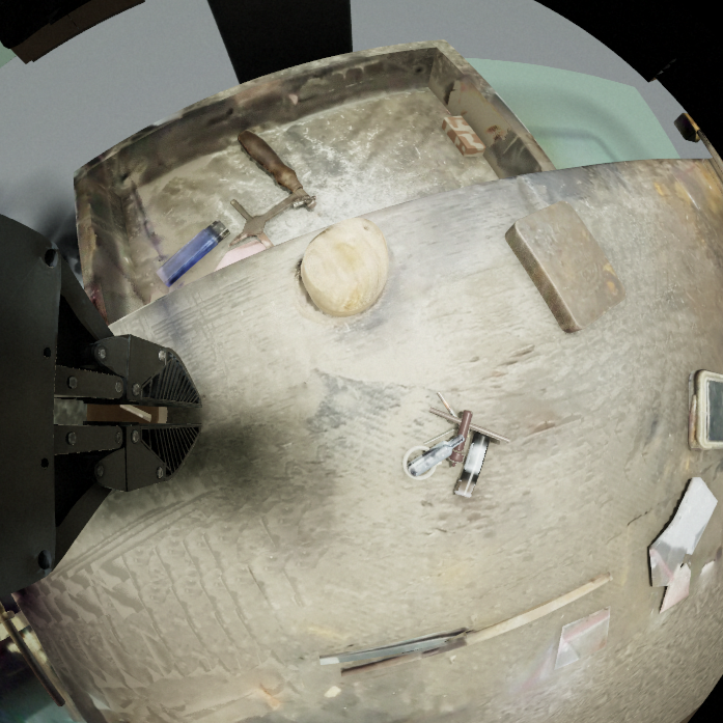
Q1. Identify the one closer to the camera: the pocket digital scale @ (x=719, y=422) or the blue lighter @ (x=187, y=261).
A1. The pocket digital scale is in front.

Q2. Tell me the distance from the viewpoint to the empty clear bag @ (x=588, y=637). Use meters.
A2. The camera is 0.210 meters from the empty clear bag @ (x=588, y=637).

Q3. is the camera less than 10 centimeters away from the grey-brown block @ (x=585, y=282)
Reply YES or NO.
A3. NO.

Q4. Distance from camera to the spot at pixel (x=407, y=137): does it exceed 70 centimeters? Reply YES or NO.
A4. NO.

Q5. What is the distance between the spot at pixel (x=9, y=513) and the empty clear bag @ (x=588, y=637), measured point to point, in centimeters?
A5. My estimate is 35.7 centimeters.

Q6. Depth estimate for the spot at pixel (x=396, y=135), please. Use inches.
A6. Maybe 15.8 inches.

